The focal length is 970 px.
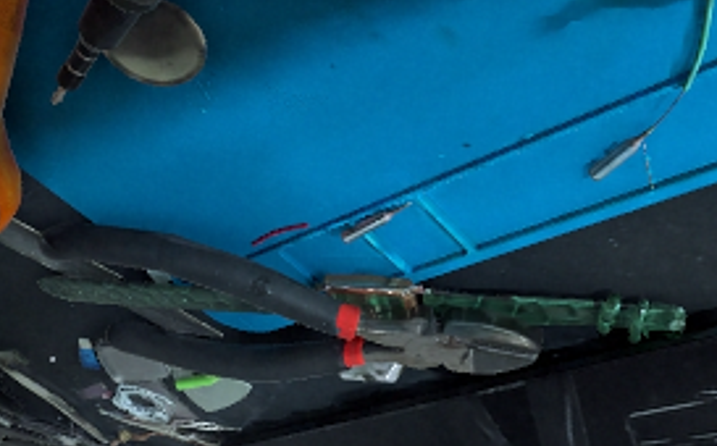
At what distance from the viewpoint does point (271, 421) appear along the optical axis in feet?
1.288

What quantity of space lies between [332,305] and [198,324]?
0.229 feet

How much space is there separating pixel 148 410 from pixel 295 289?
14.1cm

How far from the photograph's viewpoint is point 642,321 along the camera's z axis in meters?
0.289

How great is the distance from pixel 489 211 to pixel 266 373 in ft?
0.329

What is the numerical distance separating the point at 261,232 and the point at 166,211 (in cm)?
3.0

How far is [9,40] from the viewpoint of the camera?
232 mm

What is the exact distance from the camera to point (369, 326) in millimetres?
294

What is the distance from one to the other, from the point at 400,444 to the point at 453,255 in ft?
0.304

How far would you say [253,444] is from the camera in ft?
1.265

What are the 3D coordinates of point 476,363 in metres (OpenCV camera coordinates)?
(0.036, 0.044, 0.307)

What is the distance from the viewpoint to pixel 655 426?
0.968ft

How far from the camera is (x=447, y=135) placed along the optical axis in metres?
0.251

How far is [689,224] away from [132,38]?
152 mm

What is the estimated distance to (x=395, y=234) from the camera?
28.5 centimetres

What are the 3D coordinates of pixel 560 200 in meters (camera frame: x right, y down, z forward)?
(0.052, -0.006, 0.263)

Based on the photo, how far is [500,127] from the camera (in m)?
0.247

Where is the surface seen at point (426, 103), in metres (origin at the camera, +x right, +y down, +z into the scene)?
(0.016, -0.029, 0.245)
